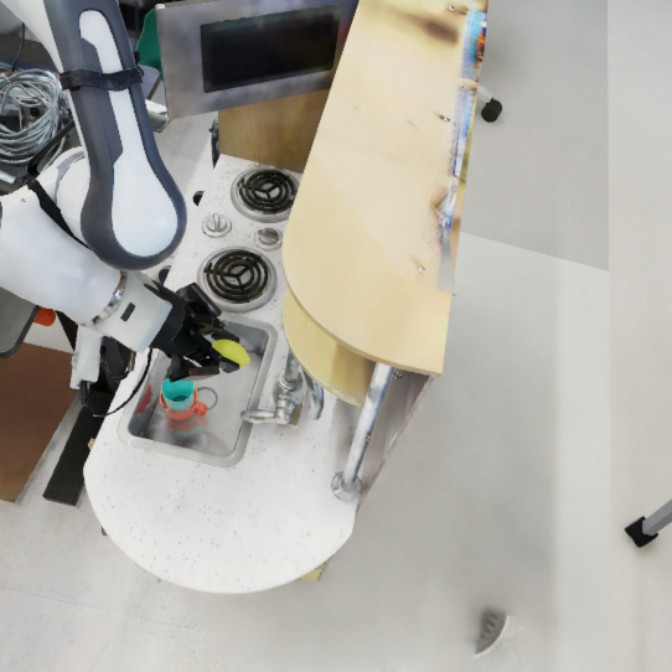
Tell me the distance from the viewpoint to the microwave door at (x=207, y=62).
35.1in
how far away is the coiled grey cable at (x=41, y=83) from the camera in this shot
39.2in
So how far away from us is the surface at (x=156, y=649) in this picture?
51.0in
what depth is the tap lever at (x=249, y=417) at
37.0in
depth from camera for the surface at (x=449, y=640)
54.0in
